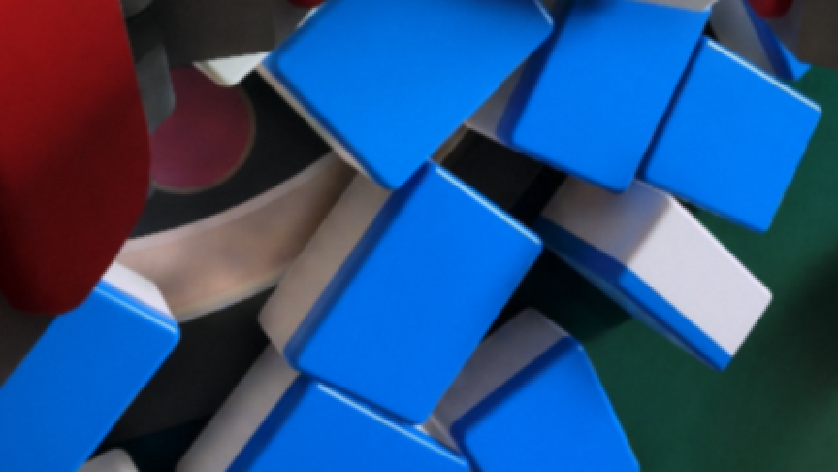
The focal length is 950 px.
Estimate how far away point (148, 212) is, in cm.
17.3
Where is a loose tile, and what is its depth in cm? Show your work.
Location: (738, 168)
Edge pixels: (698, 207), (762, 71)
Size in pixels = √((762 - 698)² + (207 - 71)²) = 150 px
True size ≈ 3.4 cm
Depth = focal length × true size / size in pixels = 950 × 3.4 / 150 = 21.5 cm
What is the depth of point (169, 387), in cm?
18.3
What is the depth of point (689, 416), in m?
0.268
